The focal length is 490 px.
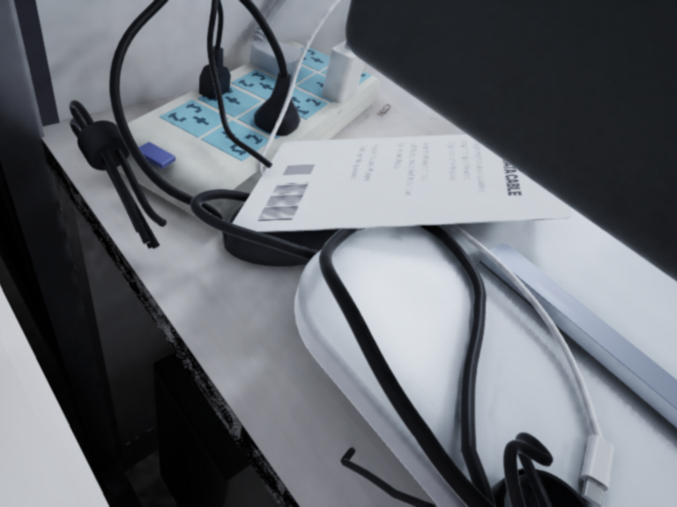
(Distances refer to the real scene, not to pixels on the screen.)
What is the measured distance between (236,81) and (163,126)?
0.095 meters

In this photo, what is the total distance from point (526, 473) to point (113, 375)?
61.6 cm

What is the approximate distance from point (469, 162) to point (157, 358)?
1.847 ft

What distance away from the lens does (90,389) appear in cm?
60.5

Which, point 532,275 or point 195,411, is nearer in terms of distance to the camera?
point 532,275

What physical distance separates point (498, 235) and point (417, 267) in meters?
0.067

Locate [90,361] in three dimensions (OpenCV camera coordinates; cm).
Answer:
(-30.1, 13.1, 56.7)

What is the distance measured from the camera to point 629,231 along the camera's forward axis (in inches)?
5.58

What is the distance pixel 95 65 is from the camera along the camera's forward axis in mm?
363

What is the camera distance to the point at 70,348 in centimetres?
52.7

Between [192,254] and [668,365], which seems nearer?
[668,365]

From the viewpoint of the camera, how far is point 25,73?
31.5cm

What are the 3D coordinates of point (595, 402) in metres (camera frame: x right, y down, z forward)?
(0.116, 0.068, 0.232)

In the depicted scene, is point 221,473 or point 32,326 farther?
point 32,326

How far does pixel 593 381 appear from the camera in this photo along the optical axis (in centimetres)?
24.1

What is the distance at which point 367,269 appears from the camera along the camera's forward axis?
25.6 cm

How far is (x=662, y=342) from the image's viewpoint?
27.1cm
